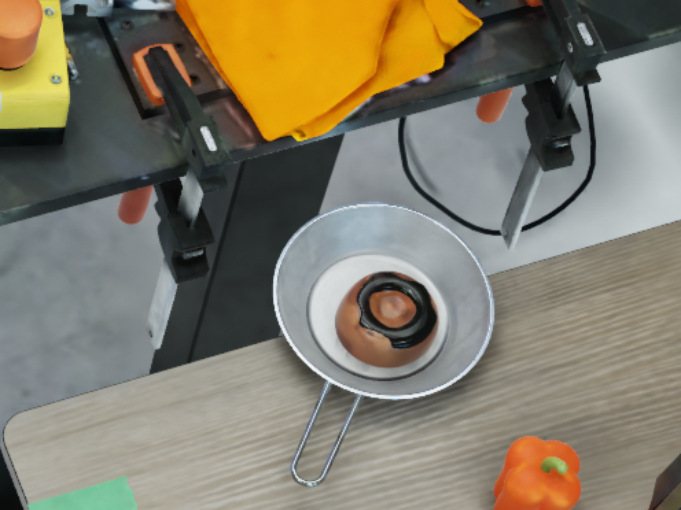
Q1. please estimate depth for the clamp seen at [190, 122]
Give it in feet. Return JSON.
A1. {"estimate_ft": 5.9}

Q2. i need the depth for the brown toy doughnut seen at [386, 333]
Give it in feet. Return JSON.
A2. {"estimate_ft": 5.8}

Q3. what depth is the orange cloth seen at [305, 70] at
Give it in feet. Return JSON.
A3. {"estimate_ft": 6.1}

Q4. Say the depth of the silver pan seen at [310, 288]. Give it in feet. Return JSON.
A4. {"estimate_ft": 5.9}

Q5. How far does the bell pepper seen at [534, 466] lie from the point of view of this shot? Give it in feet. Return JSON.
A5. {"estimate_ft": 5.6}

Q6. If I drew a straight line from the clamp seen at [190, 122] to the bell pepper seen at [534, 466], how long would it be? Give it in feet. Return JSON.
A6. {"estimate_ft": 1.0}

Q7. Where along the depth axis is the spot at pixel [354, 156], counting from the camera? Give it in feet. Return JSON.
A7. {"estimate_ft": 8.8}

